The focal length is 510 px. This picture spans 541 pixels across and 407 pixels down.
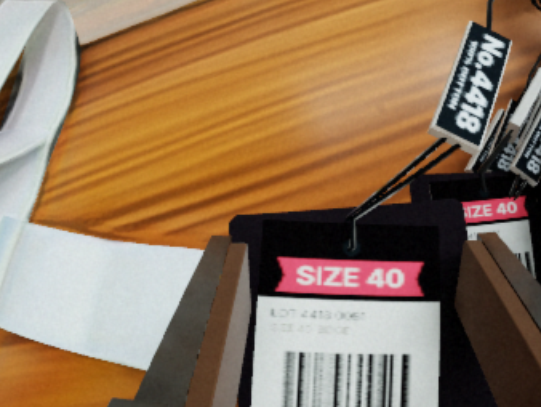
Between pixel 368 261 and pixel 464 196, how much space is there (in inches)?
2.73

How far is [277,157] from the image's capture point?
20.4 centimetres

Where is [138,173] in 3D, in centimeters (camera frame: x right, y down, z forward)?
(-5.7, -1.2, 21.6)

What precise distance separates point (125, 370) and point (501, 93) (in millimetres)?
187

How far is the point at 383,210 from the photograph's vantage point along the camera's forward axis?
0.336 ft

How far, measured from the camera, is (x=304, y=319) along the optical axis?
97 mm

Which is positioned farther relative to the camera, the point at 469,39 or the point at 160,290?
the point at 160,290

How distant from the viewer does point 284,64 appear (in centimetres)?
22.1

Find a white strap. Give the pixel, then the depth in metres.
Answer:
(24, 276), 0.199 metres

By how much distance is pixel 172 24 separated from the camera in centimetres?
24.7

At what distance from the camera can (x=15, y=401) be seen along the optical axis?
0.617 feet

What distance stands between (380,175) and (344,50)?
64 millimetres

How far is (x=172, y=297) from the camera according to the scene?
18.5cm

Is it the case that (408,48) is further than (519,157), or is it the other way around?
(408,48)

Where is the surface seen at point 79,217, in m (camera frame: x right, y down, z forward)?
(-0.085, 0.007, 0.214)

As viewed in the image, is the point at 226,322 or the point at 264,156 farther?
the point at 264,156

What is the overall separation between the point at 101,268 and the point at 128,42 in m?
0.121

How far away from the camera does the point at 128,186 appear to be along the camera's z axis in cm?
21.5
